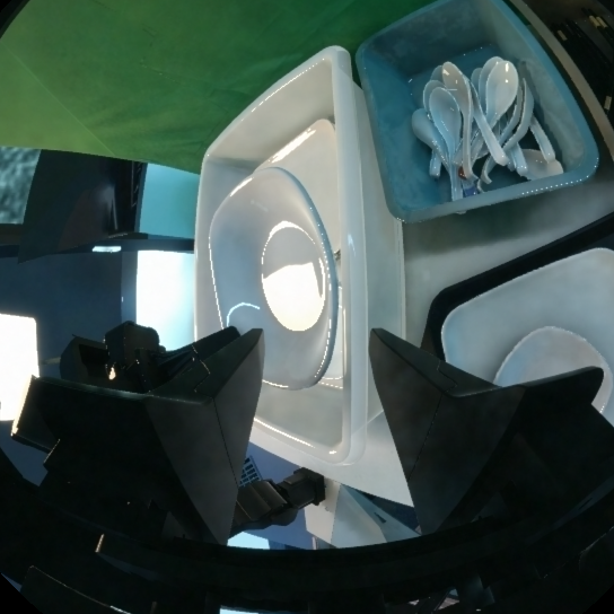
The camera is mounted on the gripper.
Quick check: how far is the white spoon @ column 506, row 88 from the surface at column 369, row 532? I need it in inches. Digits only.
27.7
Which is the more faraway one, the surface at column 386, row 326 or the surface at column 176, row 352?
surface at column 386, row 326
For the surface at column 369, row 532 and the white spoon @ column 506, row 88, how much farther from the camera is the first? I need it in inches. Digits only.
8.3
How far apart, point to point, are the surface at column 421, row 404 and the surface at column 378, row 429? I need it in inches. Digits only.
15.3
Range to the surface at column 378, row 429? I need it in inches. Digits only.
16.1
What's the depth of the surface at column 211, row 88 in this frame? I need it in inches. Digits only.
15.0
